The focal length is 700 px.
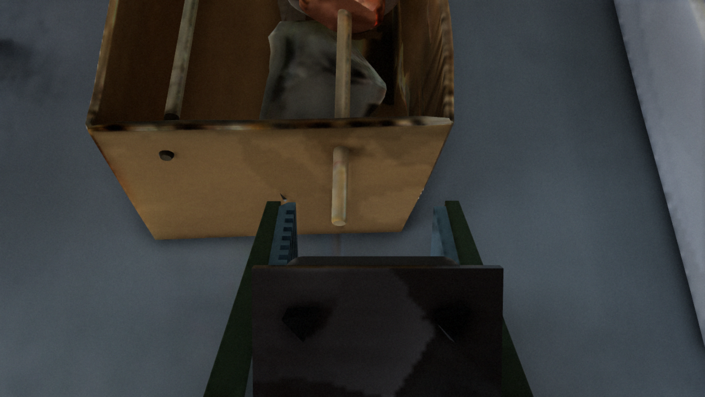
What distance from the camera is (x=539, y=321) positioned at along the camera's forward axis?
25.1 centimetres

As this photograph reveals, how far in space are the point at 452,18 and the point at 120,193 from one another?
0.533 feet

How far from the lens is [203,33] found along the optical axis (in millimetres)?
304

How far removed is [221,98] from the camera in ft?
0.948

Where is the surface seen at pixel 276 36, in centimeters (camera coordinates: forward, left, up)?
(26.1, 2.8, 6.1)

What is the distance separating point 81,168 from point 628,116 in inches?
8.85

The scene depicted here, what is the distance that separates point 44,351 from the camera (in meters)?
0.245

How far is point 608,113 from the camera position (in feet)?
0.957

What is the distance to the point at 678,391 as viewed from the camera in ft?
0.789

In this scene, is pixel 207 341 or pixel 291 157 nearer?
pixel 291 157

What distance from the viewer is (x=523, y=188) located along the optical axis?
0.903ft

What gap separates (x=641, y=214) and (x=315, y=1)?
15.0 centimetres

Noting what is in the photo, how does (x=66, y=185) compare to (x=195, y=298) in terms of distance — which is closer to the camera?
(x=195, y=298)

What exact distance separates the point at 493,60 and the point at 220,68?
0.118m

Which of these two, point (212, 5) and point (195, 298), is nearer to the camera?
point (195, 298)

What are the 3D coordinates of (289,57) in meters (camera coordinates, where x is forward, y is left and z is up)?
(0.256, 0.023, 0.052)

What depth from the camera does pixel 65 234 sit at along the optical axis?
265 mm

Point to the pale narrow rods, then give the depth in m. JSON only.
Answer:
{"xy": [173, 100], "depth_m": 0.213}
